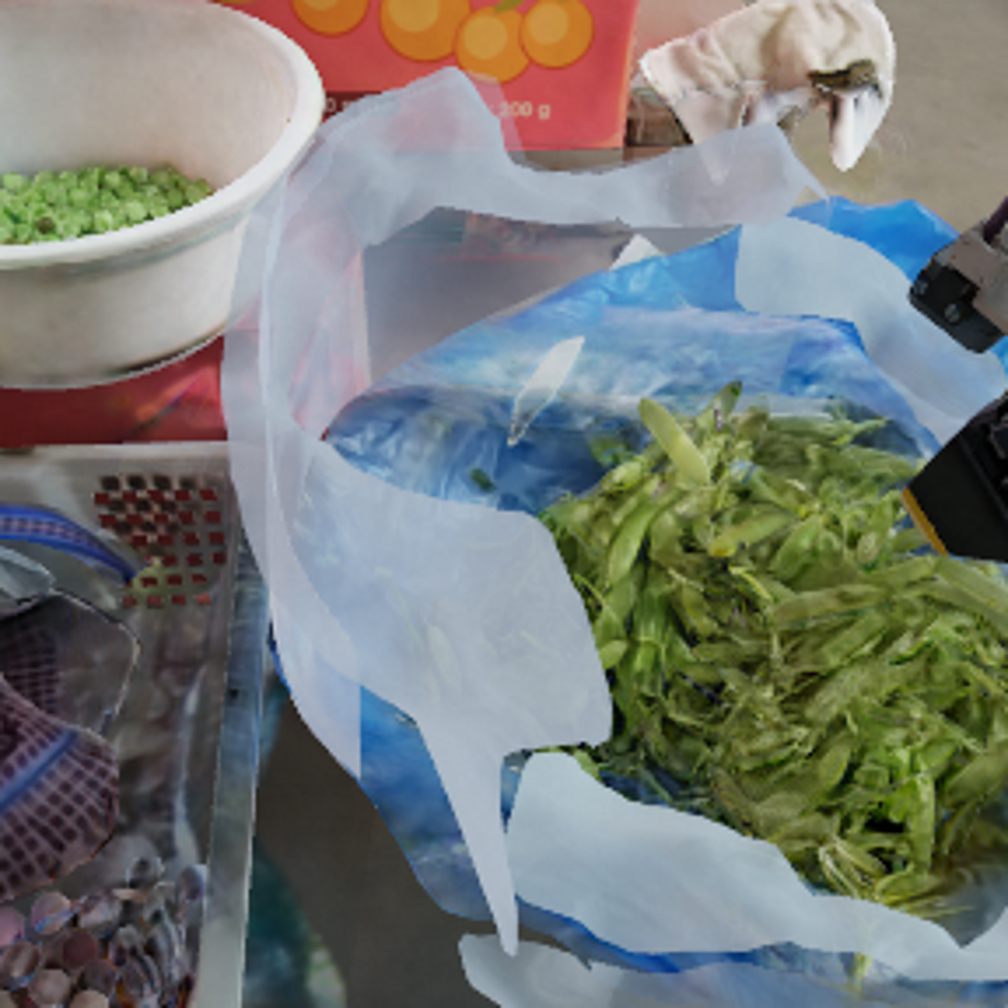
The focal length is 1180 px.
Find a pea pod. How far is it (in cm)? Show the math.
Position in the image: (792, 491)
Opposite edges: (728, 463), (840, 524)
Size in pixels = sqrt((840 - 728)^2 + (524 - 463)^2) = 128 px
True size: about 6.5 cm
Depth = focal length * true size / size in pixels = 1180 * 6.5 / 128 = 59.9 cm
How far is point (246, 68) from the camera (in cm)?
65.9
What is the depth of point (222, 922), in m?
0.484
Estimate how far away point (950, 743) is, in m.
0.536
